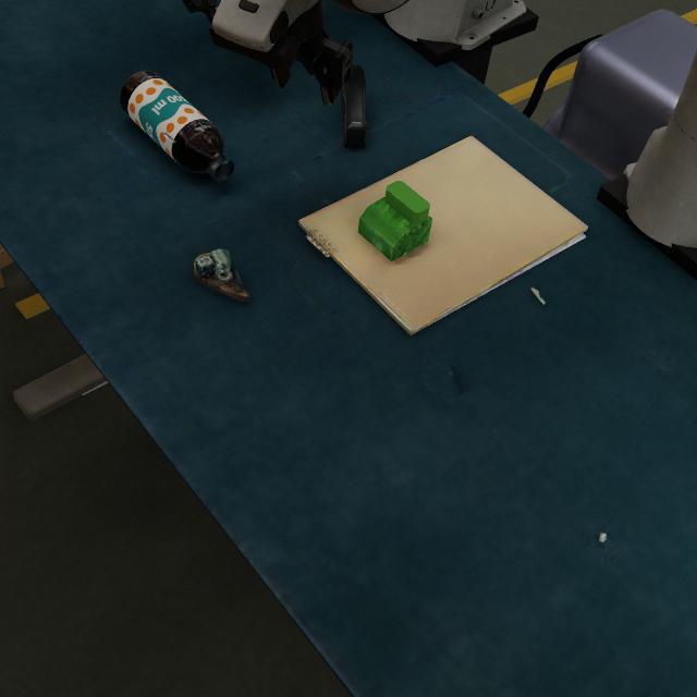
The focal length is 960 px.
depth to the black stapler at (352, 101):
126.5 cm
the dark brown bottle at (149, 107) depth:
120.8 cm
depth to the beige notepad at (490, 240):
117.6 cm
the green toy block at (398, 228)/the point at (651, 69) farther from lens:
the point at (651, 69)
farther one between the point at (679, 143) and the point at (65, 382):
the point at (65, 382)
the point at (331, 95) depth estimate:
112.3 cm
